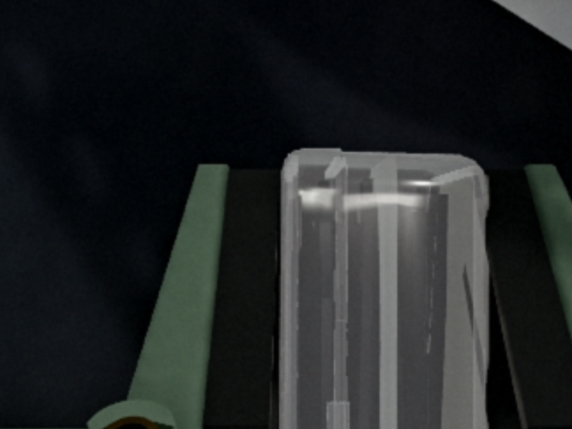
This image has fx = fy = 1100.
**Question:** Estimate depth: the spot at pixel (x=94, y=182). In inches, please.
**Answer:** 9.2 inches

**Question:** What is the true 3D distance from the spot at pixel (x=83, y=410) to the spot at pixel (x=94, y=182)? In inches, please.
**Answer:** 1.9 inches

**Question:** What's the distance to the spot at pixel (x=482, y=136) from the camera position? In inches, please.
**Answer:** 12.3 inches

**Question:** Depth to the spot at pixel (x=90, y=142), please. In inches, please.
**Answer:** 9.2 inches

**Question:** From the camera's point of view, is the spot at pixel (x=251, y=120) more than 14 inches away?
**Answer:** nope

